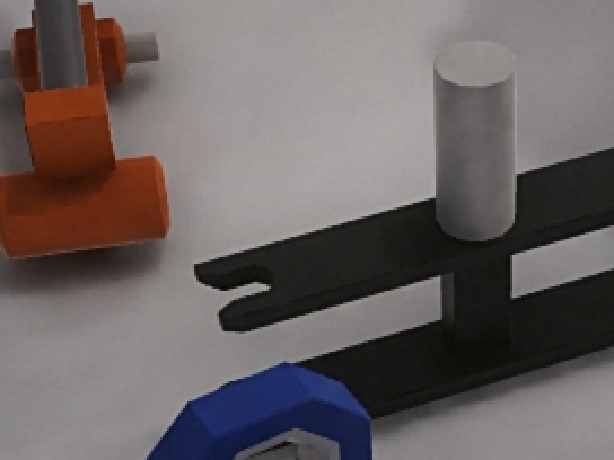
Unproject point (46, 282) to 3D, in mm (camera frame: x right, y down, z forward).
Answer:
(-46, 9, 352)

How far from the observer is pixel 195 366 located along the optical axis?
33.3cm

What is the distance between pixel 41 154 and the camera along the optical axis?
1.117 feet

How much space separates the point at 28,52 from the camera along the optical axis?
386 mm

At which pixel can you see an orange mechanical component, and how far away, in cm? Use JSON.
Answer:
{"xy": [64, 195], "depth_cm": 34.4}

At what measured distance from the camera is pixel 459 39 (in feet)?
1.322

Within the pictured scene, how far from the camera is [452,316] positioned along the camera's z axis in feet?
1.049

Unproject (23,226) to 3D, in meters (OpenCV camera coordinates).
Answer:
(-0.049, -0.001, 0.344)

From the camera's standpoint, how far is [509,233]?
0.307 m

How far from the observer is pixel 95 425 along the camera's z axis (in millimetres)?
324

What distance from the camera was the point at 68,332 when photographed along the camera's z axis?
1.120 ft
